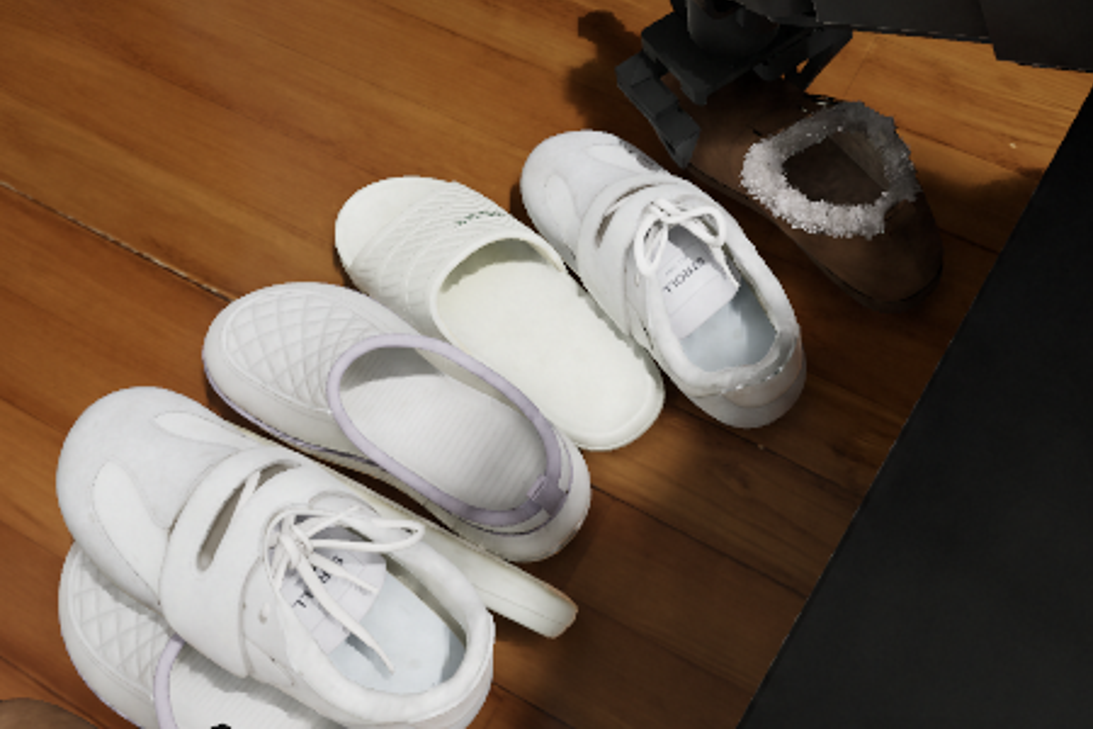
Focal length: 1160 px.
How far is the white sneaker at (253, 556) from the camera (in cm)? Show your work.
Actual size ≈ 24.4 cm
Endpoints: (63, 446), (487, 691)
Apparent size = √((487 - 63)² + (691 - 446)²) = 490 px
Depth = focal length × actual size / apparent size = 1160 × 24.4 / 490 = 57.8 cm
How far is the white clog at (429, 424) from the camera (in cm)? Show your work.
Actual size ≈ 26.2 cm
Endpoints: (221, 311), (587, 510)
Apparent size = √((587 - 221)² + (510 - 311)²) = 417 px
Depth = focal length × actual size / apparent size = 1160 × 26.2 / 417 = 72.9 cm
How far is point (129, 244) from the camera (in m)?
0.84
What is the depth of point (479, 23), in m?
0.90
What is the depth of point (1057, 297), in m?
0.49
